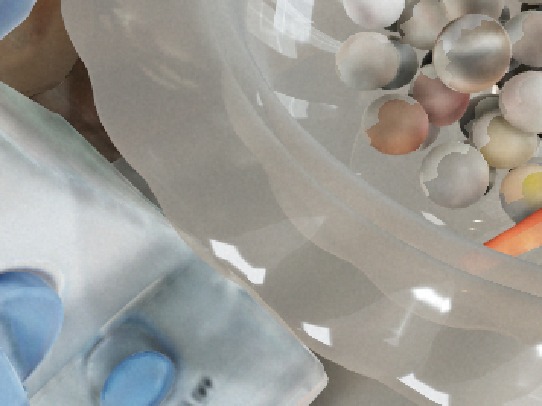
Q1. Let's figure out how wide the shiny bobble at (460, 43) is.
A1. About 0.7 inches.

